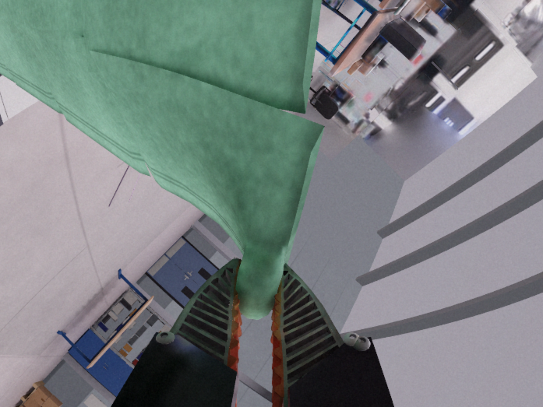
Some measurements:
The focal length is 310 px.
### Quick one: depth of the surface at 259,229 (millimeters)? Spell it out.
eighty-two millimetres

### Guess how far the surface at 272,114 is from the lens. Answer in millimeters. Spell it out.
sixty-four millimetres

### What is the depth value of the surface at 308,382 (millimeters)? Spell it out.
fifty-seven millimetres

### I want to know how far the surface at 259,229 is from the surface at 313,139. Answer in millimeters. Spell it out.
thirty millimetres

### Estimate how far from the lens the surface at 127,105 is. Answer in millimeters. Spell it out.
eighty-nine millimetres

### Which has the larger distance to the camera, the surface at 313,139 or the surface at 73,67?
the surface at 73,67

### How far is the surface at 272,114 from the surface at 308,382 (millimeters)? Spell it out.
fifty-eight millimetres

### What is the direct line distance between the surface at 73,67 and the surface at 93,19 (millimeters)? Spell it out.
thirty-four millimetres

